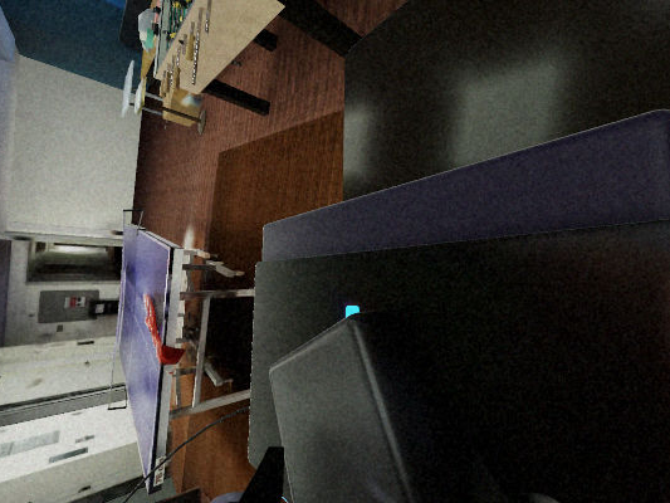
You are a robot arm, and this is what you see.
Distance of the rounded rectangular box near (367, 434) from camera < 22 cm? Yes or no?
Yes.
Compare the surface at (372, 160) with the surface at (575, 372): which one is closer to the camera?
The surface at (575, 372).
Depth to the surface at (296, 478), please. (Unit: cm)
About 19.6 cm.
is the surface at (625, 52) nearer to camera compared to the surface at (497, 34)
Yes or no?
Yes.
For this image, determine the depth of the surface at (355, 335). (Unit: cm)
About 16.2 cm.
